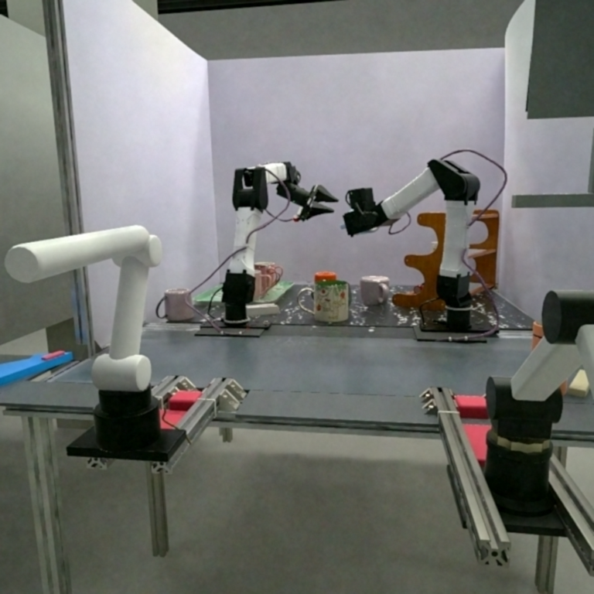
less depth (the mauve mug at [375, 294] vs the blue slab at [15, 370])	the blue slab
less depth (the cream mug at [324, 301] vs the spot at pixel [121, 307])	the spot at pixel [121, 307]
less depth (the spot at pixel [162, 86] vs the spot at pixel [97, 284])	the spot at pixel [97, 284]
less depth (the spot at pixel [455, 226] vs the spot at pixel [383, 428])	the spot at pixel [383, 428]
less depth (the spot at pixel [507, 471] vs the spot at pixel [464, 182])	the spot at pixel [507, 471]
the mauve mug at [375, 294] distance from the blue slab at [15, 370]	1.08 meters
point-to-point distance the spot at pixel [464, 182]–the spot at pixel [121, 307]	0.89 meters
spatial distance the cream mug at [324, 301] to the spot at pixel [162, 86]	0.94 meters
